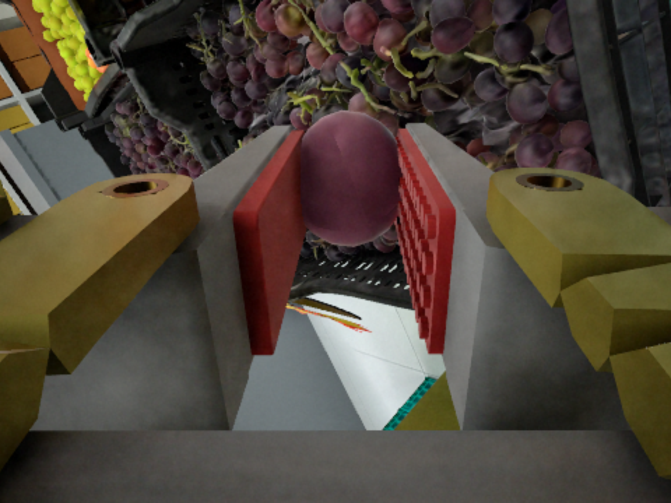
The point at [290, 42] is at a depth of 0.465m.
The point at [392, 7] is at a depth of 0.330m.
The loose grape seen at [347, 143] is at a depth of 0.086m.
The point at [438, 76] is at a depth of 0.316m.
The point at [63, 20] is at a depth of 0.855m.
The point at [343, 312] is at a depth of 0.600m.
